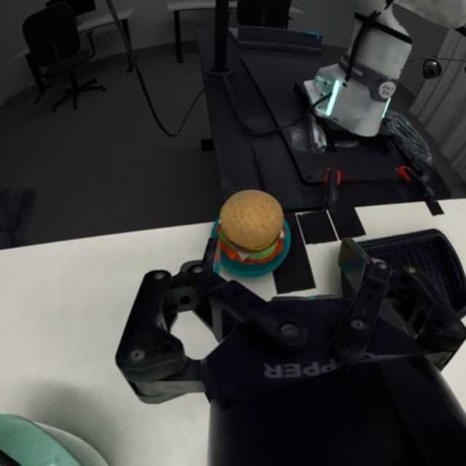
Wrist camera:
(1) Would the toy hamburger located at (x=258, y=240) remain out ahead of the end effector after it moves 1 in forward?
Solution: Yes
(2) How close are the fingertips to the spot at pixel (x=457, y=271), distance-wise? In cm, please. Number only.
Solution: 34.4
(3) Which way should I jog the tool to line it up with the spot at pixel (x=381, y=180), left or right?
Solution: right
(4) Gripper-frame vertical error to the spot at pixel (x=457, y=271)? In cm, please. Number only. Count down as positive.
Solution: +8.8
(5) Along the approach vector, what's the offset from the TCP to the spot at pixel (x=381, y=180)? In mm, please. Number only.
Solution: 274
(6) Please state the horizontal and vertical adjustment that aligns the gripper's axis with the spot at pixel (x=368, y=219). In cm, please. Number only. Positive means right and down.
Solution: [+16.9, +4.0]
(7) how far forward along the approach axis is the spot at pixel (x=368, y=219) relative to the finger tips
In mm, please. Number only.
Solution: 154
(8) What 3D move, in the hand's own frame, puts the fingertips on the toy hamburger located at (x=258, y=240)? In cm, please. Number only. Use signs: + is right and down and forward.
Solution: [-1.0, +2.6, +5.2]
